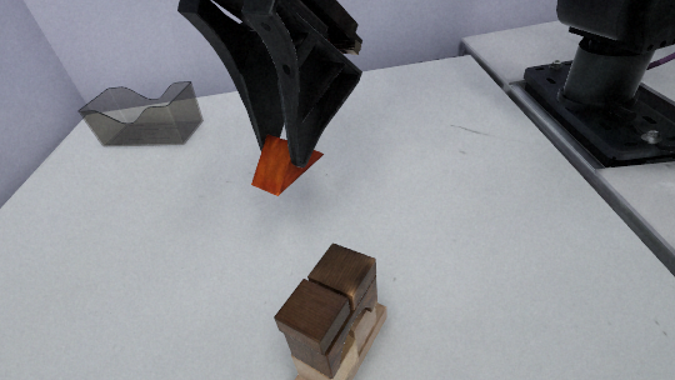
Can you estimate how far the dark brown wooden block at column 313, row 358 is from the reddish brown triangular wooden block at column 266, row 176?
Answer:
~13.8cm
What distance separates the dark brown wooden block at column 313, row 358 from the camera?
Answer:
~19.9cm
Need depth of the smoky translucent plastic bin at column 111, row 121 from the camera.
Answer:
~51.7cm
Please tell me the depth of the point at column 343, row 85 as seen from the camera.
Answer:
~27.2cm
